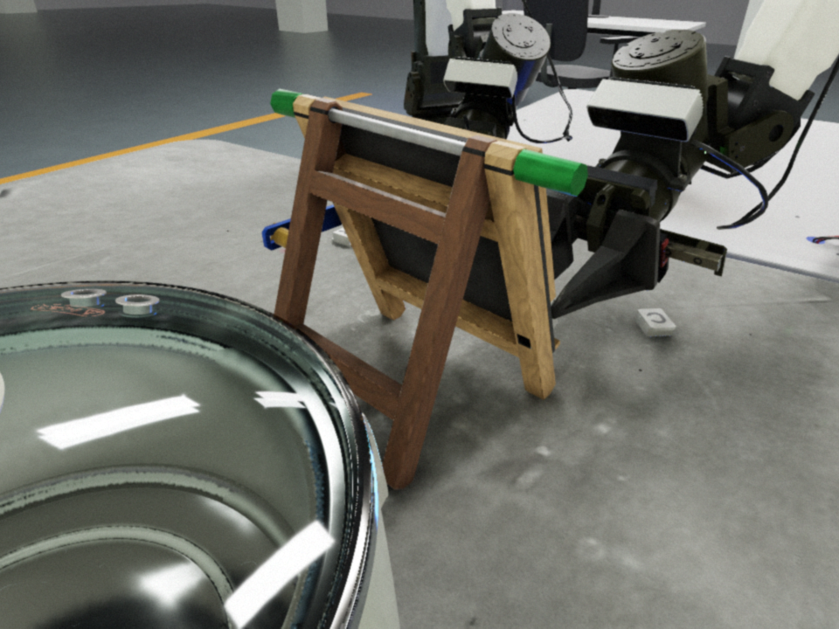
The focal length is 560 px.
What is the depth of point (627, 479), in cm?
33.0
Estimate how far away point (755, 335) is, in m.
0.467
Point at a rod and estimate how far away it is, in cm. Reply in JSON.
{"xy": [564, 176], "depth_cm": 23.7}
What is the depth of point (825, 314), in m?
0.498
